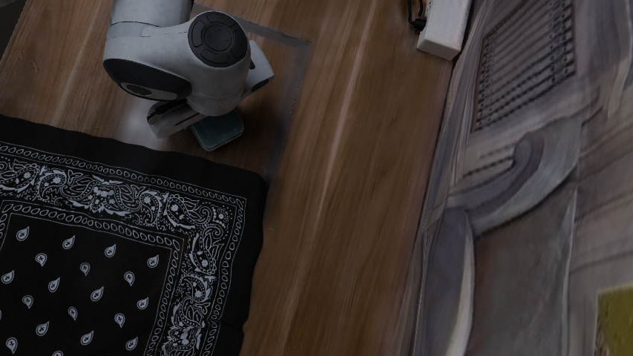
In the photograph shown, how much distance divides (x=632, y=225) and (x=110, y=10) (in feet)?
2.925

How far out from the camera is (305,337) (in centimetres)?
97.1

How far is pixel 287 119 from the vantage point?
1044 millimetres

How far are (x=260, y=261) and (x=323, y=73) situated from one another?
34.8cm

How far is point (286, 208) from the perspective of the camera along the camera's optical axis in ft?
3.314

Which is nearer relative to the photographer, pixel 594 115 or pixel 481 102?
pixel 594 115

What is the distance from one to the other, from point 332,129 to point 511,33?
0.392 meters

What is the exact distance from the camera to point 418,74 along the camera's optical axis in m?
1.104

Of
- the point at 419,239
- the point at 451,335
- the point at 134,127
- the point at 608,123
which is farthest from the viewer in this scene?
the point at 134,127

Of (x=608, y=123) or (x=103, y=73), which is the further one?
(x=103, y=73)

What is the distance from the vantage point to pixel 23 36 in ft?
3.276

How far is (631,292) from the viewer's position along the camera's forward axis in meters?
0.406

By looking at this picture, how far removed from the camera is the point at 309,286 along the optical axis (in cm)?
98.9

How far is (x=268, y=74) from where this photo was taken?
872 millimetres

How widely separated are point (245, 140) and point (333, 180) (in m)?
0.165

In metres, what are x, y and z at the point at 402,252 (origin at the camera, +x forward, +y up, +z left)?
(1.028, -0.127, -0.146)

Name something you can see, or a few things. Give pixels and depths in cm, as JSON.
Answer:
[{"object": "white power strip", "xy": [443, 41], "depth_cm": 107.4}]

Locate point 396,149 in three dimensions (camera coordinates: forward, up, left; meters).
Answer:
(1.066, 0.050, -0.141)
